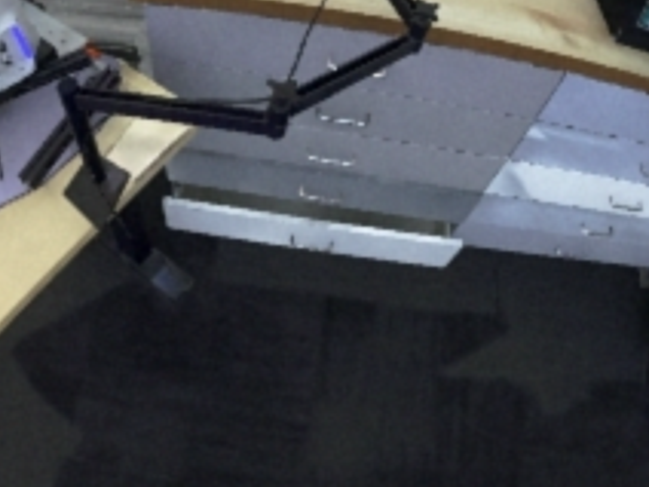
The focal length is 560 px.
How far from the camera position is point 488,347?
61.96 inches

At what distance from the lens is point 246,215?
1.342m

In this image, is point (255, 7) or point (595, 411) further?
point (595, 411)

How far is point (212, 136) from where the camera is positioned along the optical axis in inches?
46.44

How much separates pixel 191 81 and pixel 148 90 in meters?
0.198

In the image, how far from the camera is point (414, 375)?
1.507 m

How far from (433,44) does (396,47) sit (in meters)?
0.251

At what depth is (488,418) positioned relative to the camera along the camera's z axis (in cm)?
148.5

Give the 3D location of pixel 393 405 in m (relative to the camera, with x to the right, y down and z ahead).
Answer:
(0.192, 0.439, 1.462)

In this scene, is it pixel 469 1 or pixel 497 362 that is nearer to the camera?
pixel 469 1

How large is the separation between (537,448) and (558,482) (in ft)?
0.418

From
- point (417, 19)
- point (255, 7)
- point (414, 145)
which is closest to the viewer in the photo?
point (417, 19)

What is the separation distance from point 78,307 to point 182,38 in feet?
2.834

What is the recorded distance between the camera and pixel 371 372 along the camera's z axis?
149.3 centimetres

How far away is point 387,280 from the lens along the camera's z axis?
1.615 m

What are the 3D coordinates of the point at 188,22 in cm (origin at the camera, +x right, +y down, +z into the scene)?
(-23.0, -37.7, 87.9)

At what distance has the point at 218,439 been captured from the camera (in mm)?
1351
